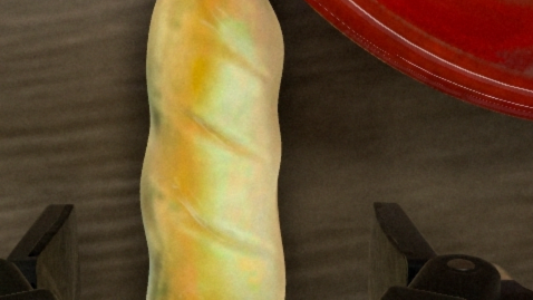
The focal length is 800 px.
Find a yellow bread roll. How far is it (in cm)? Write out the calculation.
Pixel: (194, 207)
Edge pixels: (149, 129), (279, 128)
Apparent span = √((279 - 149)² + (129 - 128)²) = 130 px
Actual span ≈ 2.8 cm
Depth = focal length × actual span / apparent span = 800 × 2.8 / 130 = 17.2 cm
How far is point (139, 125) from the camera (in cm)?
18.8
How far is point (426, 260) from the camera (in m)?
0.136
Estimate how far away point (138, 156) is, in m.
0.189
